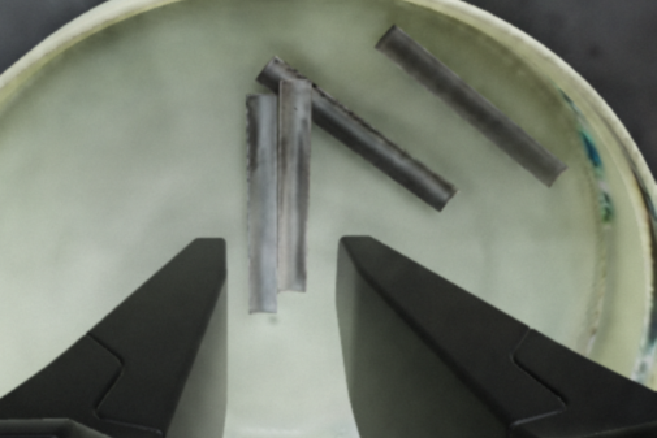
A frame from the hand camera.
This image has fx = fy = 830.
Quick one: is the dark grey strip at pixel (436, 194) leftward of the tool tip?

No.

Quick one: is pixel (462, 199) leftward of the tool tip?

No.

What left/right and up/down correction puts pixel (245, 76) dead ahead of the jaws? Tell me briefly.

I'd say 5 mm to the left and 25 mm up.

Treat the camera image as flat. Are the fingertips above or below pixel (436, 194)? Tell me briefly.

In the camera image, the fingertips are below pixel (436, 194).

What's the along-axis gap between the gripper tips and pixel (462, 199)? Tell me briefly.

10 mm more.

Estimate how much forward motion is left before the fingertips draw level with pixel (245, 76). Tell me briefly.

Pixel (245, 76): 9 mm.

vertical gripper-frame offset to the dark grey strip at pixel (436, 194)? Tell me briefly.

Just 8 mm up.

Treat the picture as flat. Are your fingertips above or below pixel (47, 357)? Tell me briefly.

In the picture, the fingertips are above pixel (47, 357).

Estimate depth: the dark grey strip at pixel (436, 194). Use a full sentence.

The dark grey strip at pixel (436, 194) sits about 116 mm away.

